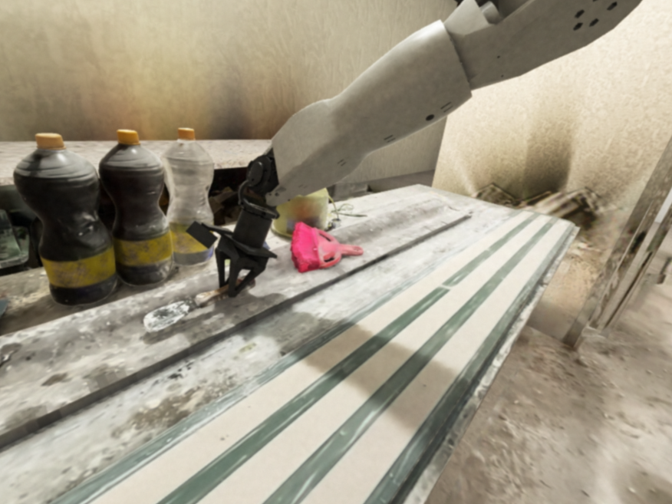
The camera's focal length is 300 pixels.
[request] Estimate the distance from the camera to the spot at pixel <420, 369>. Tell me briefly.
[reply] It's roughly 46 centimeters from the lens.
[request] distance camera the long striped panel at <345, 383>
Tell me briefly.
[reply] That's 42 centimeters.
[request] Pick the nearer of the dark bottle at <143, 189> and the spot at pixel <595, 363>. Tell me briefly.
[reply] The dark bottle at <143, 189> is nearer the lens.
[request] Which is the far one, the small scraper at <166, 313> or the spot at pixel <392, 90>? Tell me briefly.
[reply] The farther one is the small scraper at <166, 313>.
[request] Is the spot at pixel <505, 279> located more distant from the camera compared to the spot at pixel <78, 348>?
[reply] Yes.
